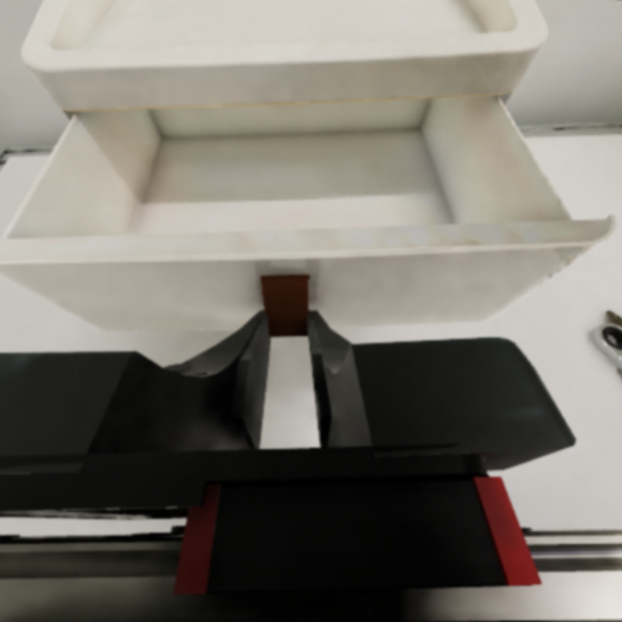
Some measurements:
**Is the spot at [619, 433] less than 30 inches from the camera?
A: No
B: Yes**
B

**Is the spot at [303, 251] less than 8.9 inches from the camera?
A: No
B: Yes**
B

**Is the spot at [290, 403] less than 20 inches from the camera?
A: No
B: Yes**
B

**Is the spot at [145, 282] less than 7.2 inches from the camera?
A: No
B: Yes**
B

